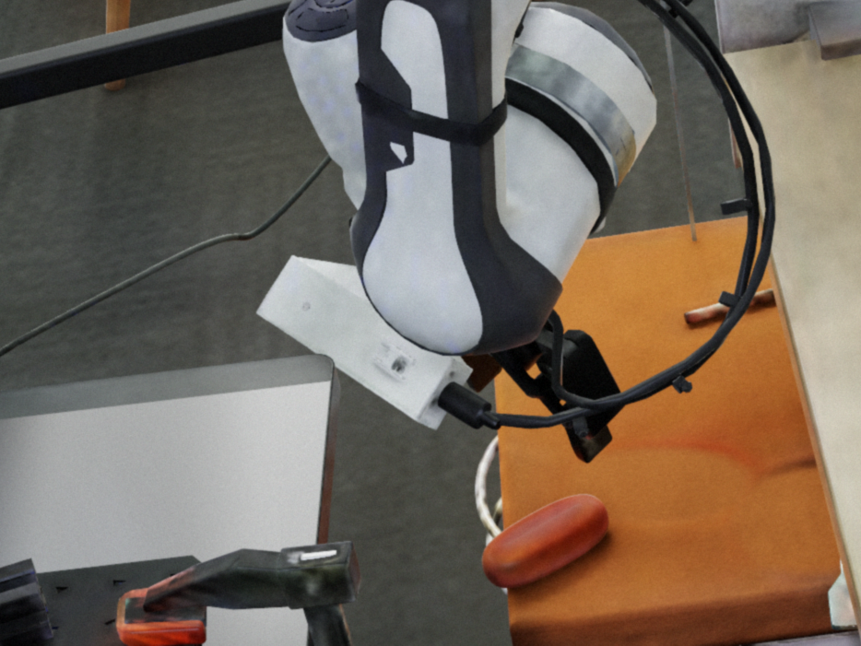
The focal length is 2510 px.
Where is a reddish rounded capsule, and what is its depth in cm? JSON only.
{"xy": [560, 529], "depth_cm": 149.6}
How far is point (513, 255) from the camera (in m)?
1.13
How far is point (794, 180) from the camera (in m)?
1.40
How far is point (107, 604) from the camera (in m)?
1.06
